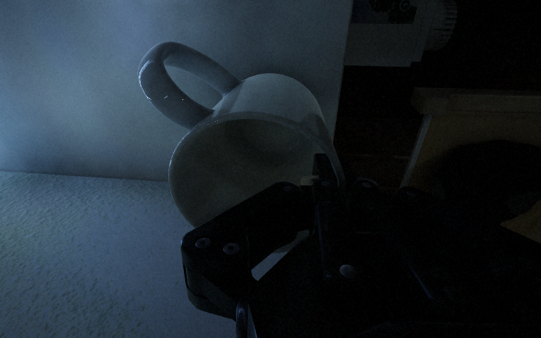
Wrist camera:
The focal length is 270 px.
Query: Can you tell how far the surface at column 418, row 208 is from the camera, in cm? Roughly is fine.
Result: 11 cm
Query: From the camera, how far is the surface at column 504, row 71, in cm? Roughly is fine.
Result: 89 cm
Query: Could you estimate how far the surface at column 301, row 284 is from the camera, in cm? Roughly is fine.
Result: 8 cm
Query: Between the surface at column 506, row 320 and the surface at column 282, row 86, which is at greater depth?
Result: The surface at column 282, row 86
Query: From the surface at column 120, row 27, how far is the surface at column 504, row 71, in cm? Roughly is fine.
Result: 112 cm
Query: If I drew a straight line from the surface at column 506, row 320 to the surface at column 282, row 86, how long would it be, in cm? Roughly is fine.
Result: 14 cm
